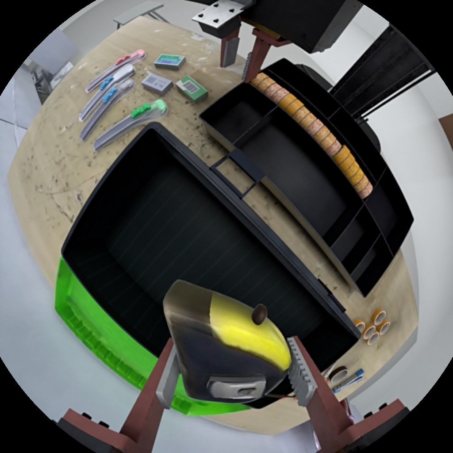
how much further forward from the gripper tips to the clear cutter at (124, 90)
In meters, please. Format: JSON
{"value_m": 0.145}
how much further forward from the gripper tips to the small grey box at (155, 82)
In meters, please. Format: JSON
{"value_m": 0.145}
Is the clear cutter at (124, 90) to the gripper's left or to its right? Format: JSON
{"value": "left"}
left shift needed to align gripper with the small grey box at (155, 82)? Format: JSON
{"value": true}
